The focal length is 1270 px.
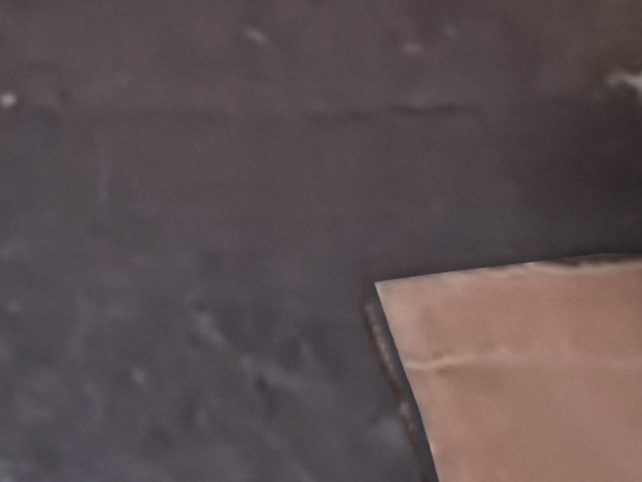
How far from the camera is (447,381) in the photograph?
0.220 meters

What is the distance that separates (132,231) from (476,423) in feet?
0.222

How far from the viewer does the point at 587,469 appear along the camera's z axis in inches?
8.71

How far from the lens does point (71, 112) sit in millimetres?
221

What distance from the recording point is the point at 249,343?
222 mm

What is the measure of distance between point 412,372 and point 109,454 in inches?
2.13

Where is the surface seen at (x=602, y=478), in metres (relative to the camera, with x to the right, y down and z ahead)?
(0.048, 0.040, 0.221)

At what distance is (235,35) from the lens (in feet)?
0.736

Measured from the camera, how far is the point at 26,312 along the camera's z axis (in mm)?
220

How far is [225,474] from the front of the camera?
22.0 cm

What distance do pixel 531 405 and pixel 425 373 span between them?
19 millimetres

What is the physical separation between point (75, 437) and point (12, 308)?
0.025 metres

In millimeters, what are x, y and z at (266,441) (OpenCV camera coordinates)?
(-10, 35, 221)

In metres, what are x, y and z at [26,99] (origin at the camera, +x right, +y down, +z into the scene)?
(-0.052, -0.025, 0.222)

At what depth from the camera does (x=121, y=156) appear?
0.222 metres

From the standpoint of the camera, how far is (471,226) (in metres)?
0.226
